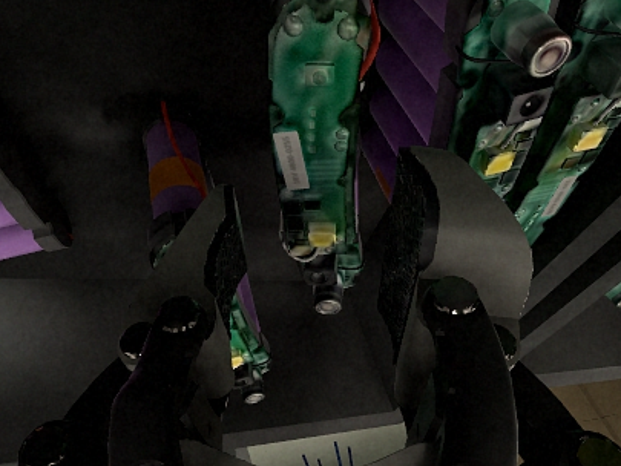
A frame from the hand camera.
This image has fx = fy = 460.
Quick one: depth of point (512, 198)?
Answer:
About 17.8cm.
please estimate depth for point (161, 436)
Answer:
About 6.4cm.
Which is nearest the camera out of point (313, 419) and point (36, 83)?
Answer:
Point (36, 83).
In this photo, does point (523, 40) lie less than 7.2cm from the point the shot was taken from? Return a boolean.
Answer:
False
How far into the scene is point (270, 428), counting from the camera?
Answer:
About 24.5cm.
How far away does point (6, 78) sit from the point where this was shot?
Answer:
About 17.5cm.
